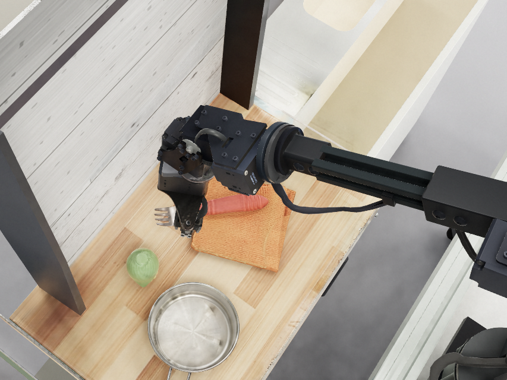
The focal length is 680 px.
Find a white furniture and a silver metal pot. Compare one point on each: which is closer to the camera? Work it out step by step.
White furniture: pixel (406, 121), depth ≈ 107.1 cm
Silver metal pot: pixel (183, 320), depth ≈ 74.5 cm
Comparison: 74.5 < 107.1
Closer: silver metal pot
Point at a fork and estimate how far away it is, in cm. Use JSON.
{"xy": [229, 201], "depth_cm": 78.4}
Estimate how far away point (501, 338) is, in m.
0.660
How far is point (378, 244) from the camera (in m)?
1.334
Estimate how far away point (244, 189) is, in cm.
52.2
